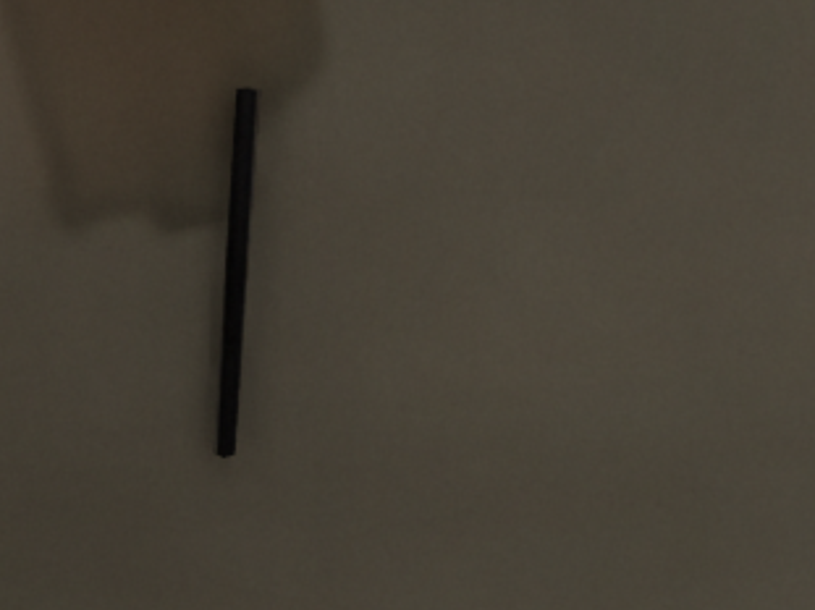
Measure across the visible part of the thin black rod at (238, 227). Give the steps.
Real size ~ 2.9 cm
Edge pixels: (222, 457), (249, 86)
Size in the image = sqrt((249 - 222)**2 + (457 - 86)**2) = 372 px
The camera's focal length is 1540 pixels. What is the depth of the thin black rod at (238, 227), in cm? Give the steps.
Distance = focal length * real size / size in the image = 1540 * 2.9 / 372 = 12.0 cm
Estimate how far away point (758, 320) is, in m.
0.122
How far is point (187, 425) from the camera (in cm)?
12.5
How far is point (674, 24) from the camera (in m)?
0.112
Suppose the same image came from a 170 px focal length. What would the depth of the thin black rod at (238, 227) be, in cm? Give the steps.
Distance = focal length * real size / size in the image = 170 * 2.9 / 372 = 1.3 cm
